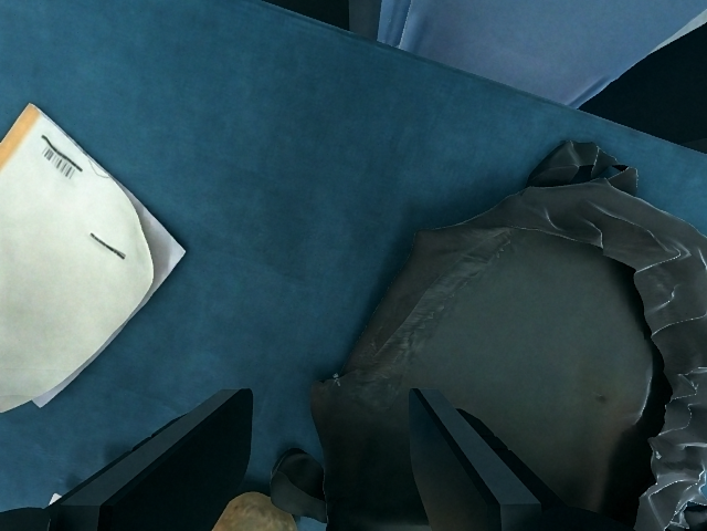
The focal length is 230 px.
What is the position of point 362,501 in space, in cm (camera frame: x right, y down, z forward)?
(1.0, 24.6, 23.8)

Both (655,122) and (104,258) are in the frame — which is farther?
(655,122)

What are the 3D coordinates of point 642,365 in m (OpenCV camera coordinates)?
(0.255, 0.088, 0.201)

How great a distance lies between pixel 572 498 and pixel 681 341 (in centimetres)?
19.2

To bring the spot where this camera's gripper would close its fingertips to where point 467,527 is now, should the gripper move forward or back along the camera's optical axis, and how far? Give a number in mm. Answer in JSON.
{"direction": "back", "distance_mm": 26}

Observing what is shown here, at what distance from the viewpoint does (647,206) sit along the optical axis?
0.499ft

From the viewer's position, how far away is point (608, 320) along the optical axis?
0.192 metres

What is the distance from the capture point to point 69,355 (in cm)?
20.2

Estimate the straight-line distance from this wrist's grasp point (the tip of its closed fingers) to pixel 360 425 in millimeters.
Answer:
197

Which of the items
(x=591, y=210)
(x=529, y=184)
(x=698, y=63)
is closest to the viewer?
(x=591, y=210)

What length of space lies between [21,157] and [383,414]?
0.361 meters

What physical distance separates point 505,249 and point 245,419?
0.620 ft

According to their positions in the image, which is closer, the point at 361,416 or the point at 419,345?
the point at 419,345

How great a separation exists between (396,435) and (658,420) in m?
0.249

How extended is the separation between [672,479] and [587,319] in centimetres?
16.2

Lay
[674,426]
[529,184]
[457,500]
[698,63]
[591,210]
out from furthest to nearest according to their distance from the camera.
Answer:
[698,63]
[674,426]
[529,184]
[591,210]
[457,500]

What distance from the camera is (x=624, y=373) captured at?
0.202m

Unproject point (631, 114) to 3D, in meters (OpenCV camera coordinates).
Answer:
(0.355, -0.193, 0.292)

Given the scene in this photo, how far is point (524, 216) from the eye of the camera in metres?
0.134

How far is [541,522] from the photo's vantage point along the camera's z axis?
0.079 feet

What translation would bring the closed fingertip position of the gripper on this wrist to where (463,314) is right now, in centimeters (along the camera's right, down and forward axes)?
(9.7, -0.3, 13.0)

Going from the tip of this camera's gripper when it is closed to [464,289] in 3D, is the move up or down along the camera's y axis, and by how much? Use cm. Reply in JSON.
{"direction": "up", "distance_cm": 2.5}

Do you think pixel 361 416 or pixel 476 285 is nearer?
pixel 476 285

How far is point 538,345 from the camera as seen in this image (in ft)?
0.654

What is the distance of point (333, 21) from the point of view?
23.7cm

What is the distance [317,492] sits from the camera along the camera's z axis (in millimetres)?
220

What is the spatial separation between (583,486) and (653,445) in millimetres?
79
